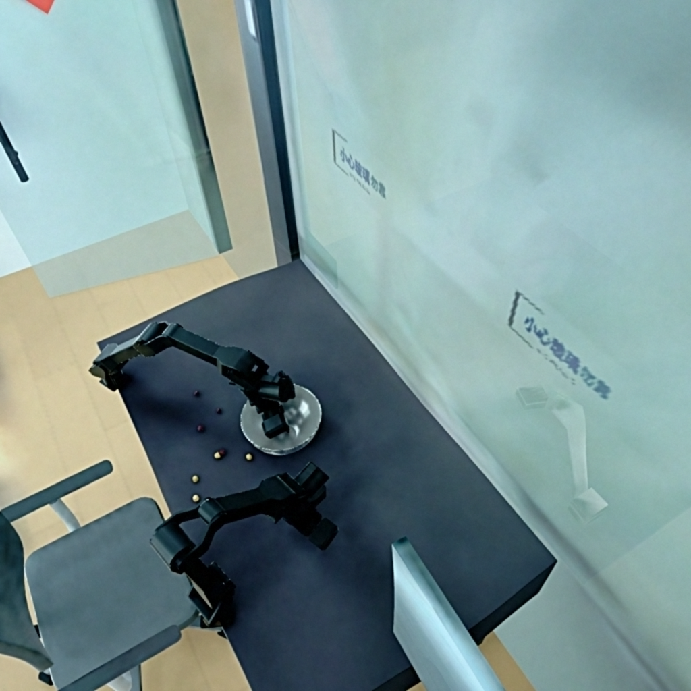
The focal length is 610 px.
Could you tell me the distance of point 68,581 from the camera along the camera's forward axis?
179.4 centimetres

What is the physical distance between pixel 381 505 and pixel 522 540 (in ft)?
1.126

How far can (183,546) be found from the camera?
1.049m

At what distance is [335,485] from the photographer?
1.554 metres

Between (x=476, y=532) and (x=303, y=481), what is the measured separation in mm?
460

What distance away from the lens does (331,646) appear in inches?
51.43

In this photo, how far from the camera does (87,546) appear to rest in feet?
6.109

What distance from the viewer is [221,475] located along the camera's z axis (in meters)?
1.583

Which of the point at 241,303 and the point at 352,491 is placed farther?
the point at 241,303

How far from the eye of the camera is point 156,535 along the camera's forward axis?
1.064 meters

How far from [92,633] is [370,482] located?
901 millimetres

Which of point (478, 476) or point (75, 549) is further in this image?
point (75, 549)

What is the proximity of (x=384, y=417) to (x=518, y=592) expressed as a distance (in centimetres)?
55.0

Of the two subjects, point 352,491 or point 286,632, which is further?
point 352,491

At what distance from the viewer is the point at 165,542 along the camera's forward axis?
105.4 cm

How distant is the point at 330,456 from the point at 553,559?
59.2cm

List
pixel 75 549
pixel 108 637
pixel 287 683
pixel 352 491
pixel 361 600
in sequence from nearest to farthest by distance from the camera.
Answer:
pixel 287 683 → pixel 361 600 → pixel 352 491 → pixel 108 637 → pixel 75 549

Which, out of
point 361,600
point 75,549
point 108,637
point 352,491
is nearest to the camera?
point 361,600

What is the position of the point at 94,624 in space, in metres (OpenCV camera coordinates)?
(-0.702, 0.782, 1.712)

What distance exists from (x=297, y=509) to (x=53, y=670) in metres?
0.923

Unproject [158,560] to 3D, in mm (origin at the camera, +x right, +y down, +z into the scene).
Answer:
(-557, 642, 1826)

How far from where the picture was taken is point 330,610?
135.5 centimetres

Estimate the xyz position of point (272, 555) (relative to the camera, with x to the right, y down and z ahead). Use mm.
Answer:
(-173, 494, 1441)
